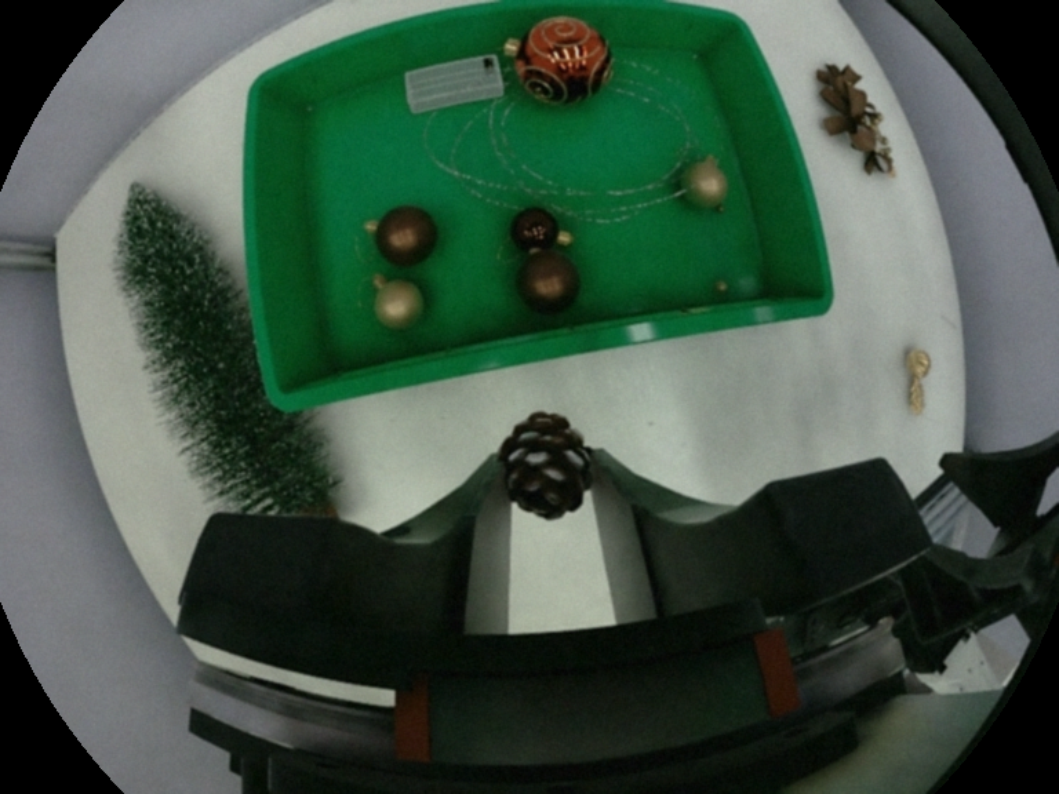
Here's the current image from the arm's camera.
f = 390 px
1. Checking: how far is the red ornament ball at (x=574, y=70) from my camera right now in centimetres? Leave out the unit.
17.4
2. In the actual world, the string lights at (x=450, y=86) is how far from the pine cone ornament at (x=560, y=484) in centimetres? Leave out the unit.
26.0
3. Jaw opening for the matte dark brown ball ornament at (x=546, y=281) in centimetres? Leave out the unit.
3.8
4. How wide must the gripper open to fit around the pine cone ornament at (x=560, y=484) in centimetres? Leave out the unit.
3.4
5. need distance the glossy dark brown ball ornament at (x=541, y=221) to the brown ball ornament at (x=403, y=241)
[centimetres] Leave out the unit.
8.0
